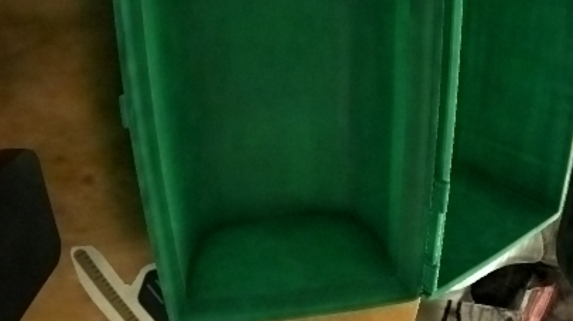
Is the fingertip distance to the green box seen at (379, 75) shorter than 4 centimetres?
No

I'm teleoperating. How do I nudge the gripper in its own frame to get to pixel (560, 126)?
Right 9.3 centimetres, down 2.5 centimetres and forward 8.9 centimetres

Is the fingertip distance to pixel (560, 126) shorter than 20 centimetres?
Yes

